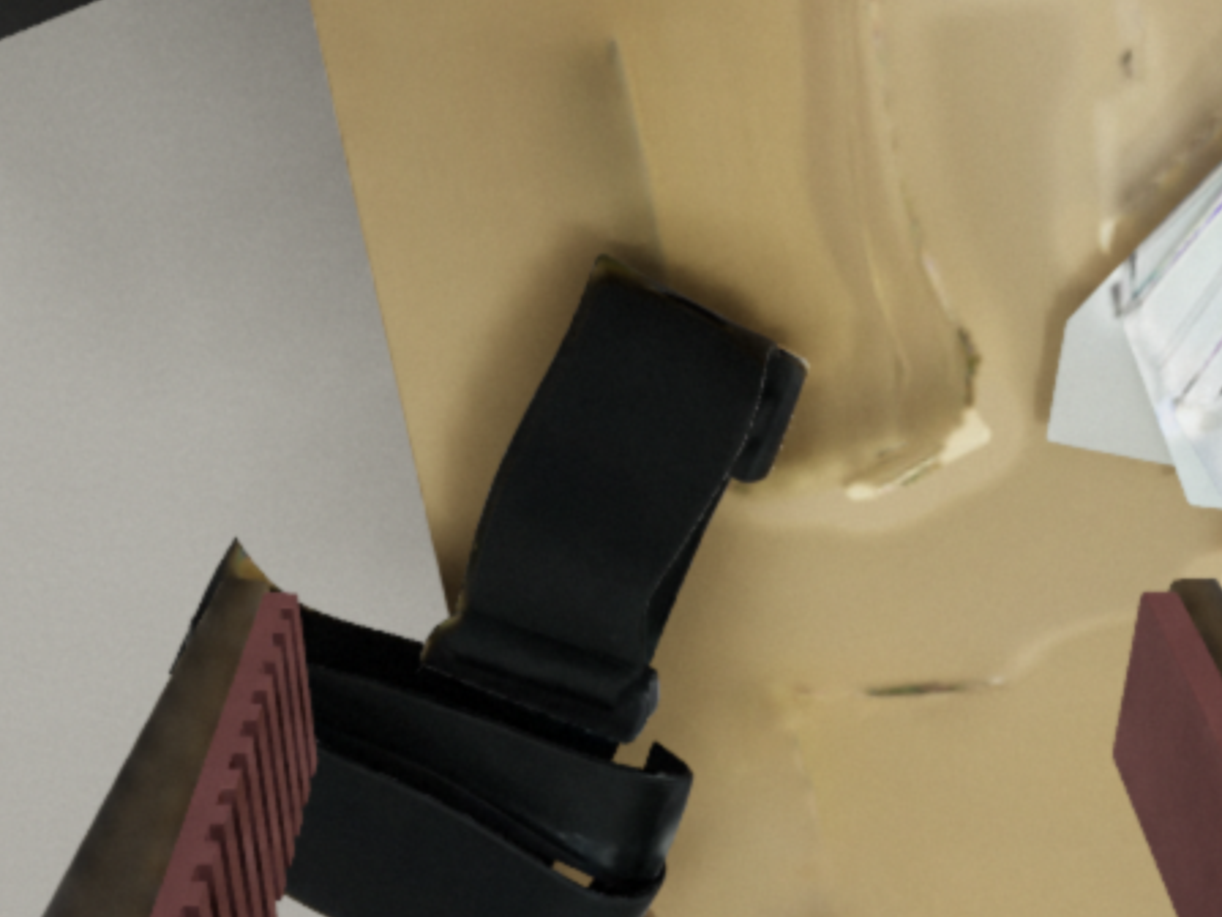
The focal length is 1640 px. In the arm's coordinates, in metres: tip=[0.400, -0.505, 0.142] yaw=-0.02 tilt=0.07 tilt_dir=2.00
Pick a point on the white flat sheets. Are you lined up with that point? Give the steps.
White flat sheets: at (1171, 369)
Spot straight below the gripper: (699, 190)
Offset right in the image ≈ 0.087 m
Offset up in the image ≈ -0.029 m
Image right, in the arm's axes = (cos(yaw), sin(yaw)) = (cos(-0.02), sin(-0.02)) = (1.000, -0.020)
Image up, in the arm's axes = (-sin(yaw), cos(yaw)) = (0.020, 1.000)
Move = offset right × image right + offset up × image up = 0.087 × (1.000, -0.020) + (-0.029) × (0.020, 1.000) = (0.086, -0.031) m
New position = tip + move = (0.400, -0.505) + (0.086, -0.031) = (0.486, -0.536) m
Length of the move = √(0.086² + (-0.031)²) = 0.091 m
Lined up (within 0.02 m)? 0.091 ≥ 0.02, so no
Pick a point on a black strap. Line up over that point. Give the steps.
Black strap: at (533, 642)
Spot straight below the gripper: (699, 190)
Offset right in the image ≈ -0.028 m
Offset up in the image ≈ -0.079 m
Image right, in the arm's axes = (cos(yaw), sin(yaw)) = (cos(-0.02), sin(-0.02)) = (1.000, -0.020)
Image up, in the arm's axes = (-sin(yaw), cos(yaw)) = (0.020, 1.000)
Move = offset right × image right + offset up × image up = -0.028 × (1.000, -0.020) + (-0.079) × (0.020, 1.000) = (-0.030, -0.078) m
New position = tip + move = (0.400, -0.505) + (-0.030, -0.078) = (0.370, -0.583) m
Length of the move = √((-0.030)² + (-0.078)²) = 0.084 m
Already lined up (within 0.02 m)? 0.084 ≥ 0.02, so no
